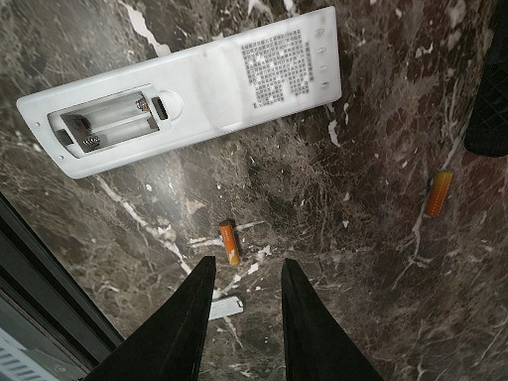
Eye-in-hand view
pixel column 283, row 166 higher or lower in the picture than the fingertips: higher
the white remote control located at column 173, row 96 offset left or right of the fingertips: left 0.042 m
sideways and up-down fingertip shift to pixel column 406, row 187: right 0.140 m, up 0.007 m
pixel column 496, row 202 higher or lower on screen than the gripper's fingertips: higher
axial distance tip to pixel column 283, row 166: 0.070 m
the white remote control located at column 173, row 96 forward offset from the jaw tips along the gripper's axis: 0.049 m
